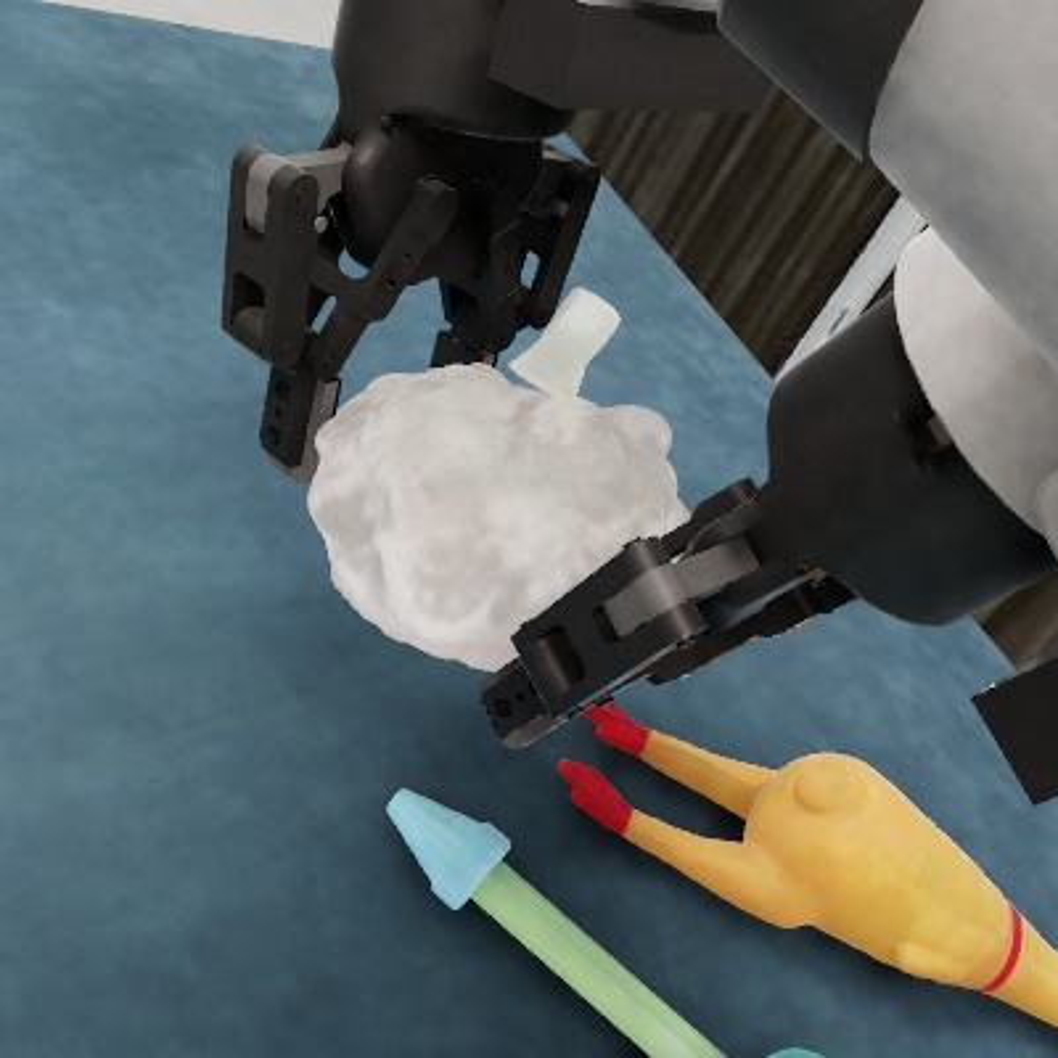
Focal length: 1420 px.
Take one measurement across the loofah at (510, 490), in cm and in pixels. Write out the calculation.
Actual span ≈ 11.4 cm
Opposite edges: (331, 572), (665, 420)
Span in the image = √((665 - 331)² + (572 - 420)²) = 367 px
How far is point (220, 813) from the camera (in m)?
0.493
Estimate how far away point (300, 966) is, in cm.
46.4
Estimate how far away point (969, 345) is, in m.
0.285
